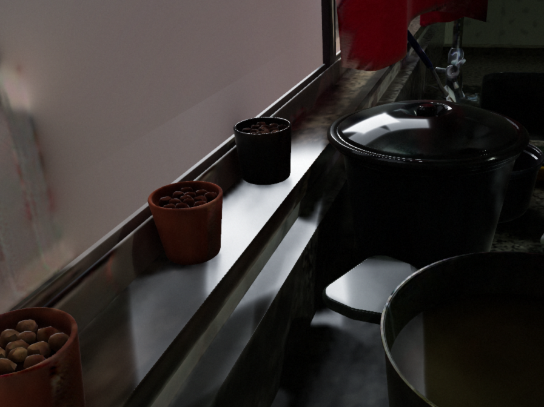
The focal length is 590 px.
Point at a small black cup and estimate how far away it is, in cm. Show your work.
Position in the image: (256, 150)
Opposite edges: (237, 151), (290, 151)
Span in pixels = 290 - 237 = 53 px
Actual span ≈ 4.5 cm
Distance from the camera = focal length × actual span / span in pixels = 590 × 4.5 / 53 = 50.1 cm
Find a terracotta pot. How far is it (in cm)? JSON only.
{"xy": [192, 207], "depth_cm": 35.8}
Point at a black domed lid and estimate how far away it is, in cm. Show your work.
Position in the image: (398, 140)
Opposite edges: (327, 136), (529, 136)
Span in pixels = 529 - 327 = 202 px
Actual span ≈ 18.2 cm
Distance from the camera = focal length × actual span / span in pixels = 590 × 18.2 / 202 = 53.2 cm
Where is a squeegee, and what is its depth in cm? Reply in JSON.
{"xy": [449, 91], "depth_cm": 114.8}
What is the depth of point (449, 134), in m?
0.50
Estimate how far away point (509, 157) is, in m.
0.49
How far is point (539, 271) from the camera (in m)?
0.46
